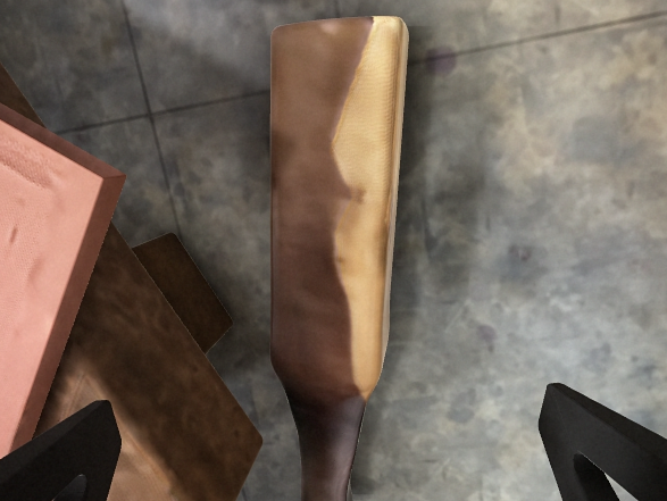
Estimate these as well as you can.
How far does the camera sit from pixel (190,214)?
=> 30 centimetres
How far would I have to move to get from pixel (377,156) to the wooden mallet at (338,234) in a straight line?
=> 4 centimetres
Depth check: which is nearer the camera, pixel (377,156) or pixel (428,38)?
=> pixel (377,156)
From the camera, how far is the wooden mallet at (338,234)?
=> 23 centimetres
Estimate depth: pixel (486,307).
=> 28 centimetres
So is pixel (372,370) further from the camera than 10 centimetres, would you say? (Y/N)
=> Y
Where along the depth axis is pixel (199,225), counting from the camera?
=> 30 centimetres
